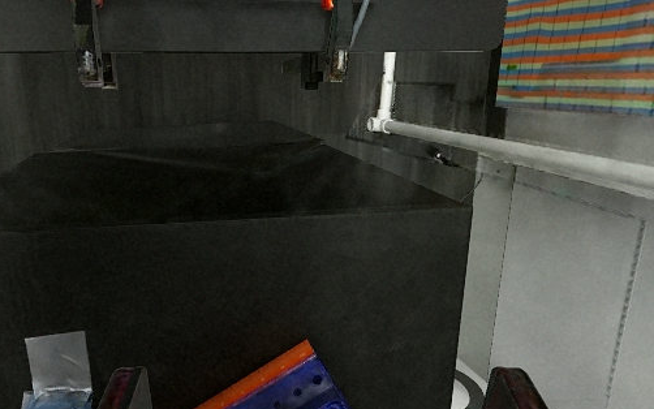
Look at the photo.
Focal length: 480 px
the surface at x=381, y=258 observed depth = 47.0 cm
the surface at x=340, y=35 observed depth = 44.5 cm
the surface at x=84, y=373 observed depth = 40.8 cm
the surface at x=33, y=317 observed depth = 38.4 cm
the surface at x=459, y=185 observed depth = 161.2 cm
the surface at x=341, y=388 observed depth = 49.4 cm
